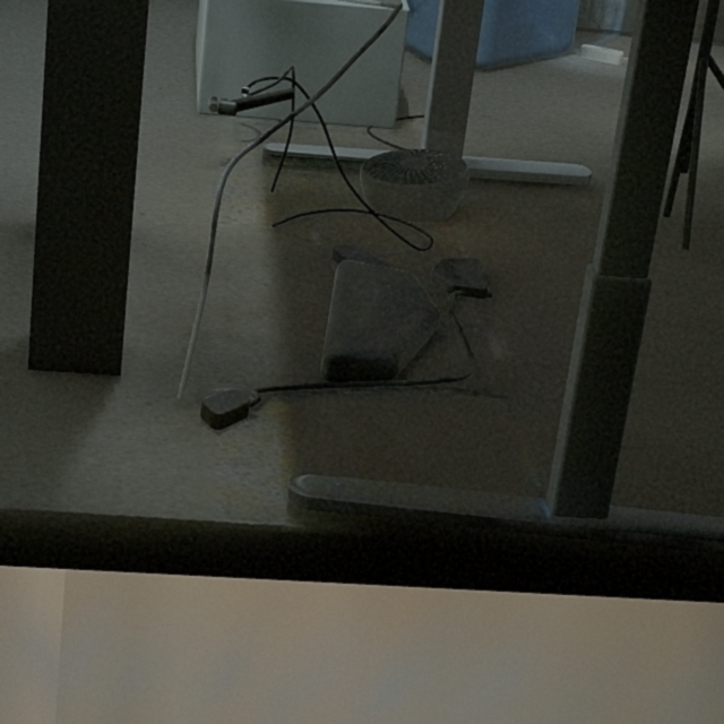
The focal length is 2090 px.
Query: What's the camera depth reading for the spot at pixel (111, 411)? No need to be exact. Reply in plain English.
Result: About 3.1 m from the camera.
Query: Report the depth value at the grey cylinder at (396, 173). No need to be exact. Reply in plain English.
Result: Around 3.9 m.
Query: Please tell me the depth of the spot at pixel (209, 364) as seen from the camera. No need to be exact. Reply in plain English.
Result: Close to 3.2 m.
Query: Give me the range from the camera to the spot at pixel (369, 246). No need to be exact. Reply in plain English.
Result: Maybe 3.8 m.
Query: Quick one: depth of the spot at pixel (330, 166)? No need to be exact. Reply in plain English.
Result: The spot at pixel (330, 166) sits about 4.1 m away.
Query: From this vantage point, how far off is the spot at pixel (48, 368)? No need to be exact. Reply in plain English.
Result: Approximately 3.2 m.
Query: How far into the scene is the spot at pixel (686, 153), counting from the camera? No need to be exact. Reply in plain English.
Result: Its depth is about 4.0 m.
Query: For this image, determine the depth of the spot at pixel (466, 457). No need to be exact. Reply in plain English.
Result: Around 3.1 m.
